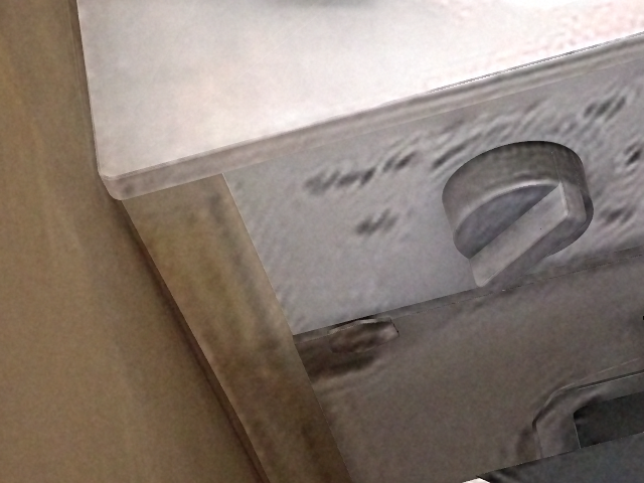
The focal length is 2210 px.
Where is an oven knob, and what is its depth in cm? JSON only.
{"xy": [504, 211], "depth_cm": 57.1}
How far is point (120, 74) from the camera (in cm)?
55.4
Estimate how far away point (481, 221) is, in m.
0.57
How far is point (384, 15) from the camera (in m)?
0.55
